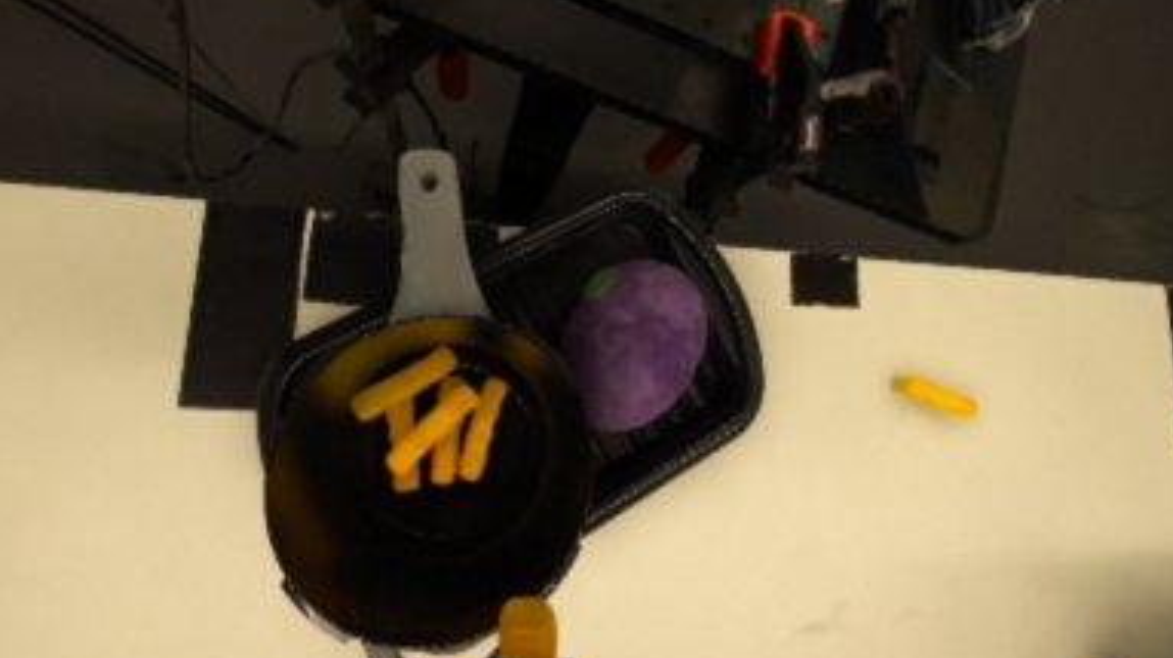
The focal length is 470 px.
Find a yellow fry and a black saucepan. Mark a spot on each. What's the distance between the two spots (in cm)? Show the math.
Yellow fry: pixel (405, 454), depth ≈ 22.0 cm
Black saucepan: pixel (396, 573), depth ≈ 20.1 cm
Offset across the image ≈ 4.6 cm
Depth offset = 22.0 - 20.1 = 1.9 cm
Straight-line distance = √(offset across the image² + depth offset²) = √(4.6² + 1.9²) = 5.0 cm
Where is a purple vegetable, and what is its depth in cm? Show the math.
Pixel: (641, 374)
Edges: (571, 315), (691, 375)
Size in the image = √((691 - 571)² + (375 - 315)²) = 134 px
Physical size ≈ 6.3 cm
Distance from the camera = focal length · physical size / size in the image = 470 · 6.3 / 134 = 22.1 cm
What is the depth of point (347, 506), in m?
0.22
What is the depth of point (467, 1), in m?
0.27
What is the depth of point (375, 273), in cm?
25.4
